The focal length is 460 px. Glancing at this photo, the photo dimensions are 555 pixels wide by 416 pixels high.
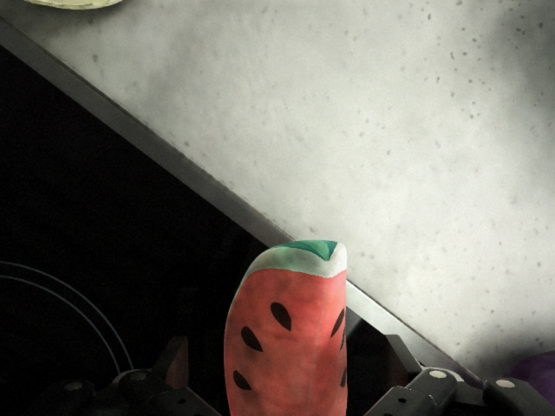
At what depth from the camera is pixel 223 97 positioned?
8.41 inches

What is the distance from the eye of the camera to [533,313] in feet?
0.740

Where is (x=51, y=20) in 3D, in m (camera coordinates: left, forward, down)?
(0.102, 0.209, -0.085)

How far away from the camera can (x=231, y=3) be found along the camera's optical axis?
0.211 m

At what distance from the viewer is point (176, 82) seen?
212 mm

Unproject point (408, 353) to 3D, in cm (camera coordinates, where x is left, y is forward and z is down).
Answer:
(-4.8, 16.8, 5.3)

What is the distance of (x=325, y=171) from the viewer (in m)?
0.218

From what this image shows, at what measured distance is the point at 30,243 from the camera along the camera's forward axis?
0.211m

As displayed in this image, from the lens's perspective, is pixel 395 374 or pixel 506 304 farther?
pixel 506 304

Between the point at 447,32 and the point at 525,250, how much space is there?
4.35 inches

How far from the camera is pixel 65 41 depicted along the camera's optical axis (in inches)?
8.26

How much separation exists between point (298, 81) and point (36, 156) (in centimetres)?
12.4

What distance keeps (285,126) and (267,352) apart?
0.103 meters

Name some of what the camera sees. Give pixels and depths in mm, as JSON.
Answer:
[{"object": "watermelon slice toy", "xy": [287, 338], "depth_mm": 163}]

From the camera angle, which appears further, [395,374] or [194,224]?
[194,224]

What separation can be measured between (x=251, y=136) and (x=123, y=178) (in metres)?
0.061

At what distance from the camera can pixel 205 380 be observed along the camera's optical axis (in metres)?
0.219
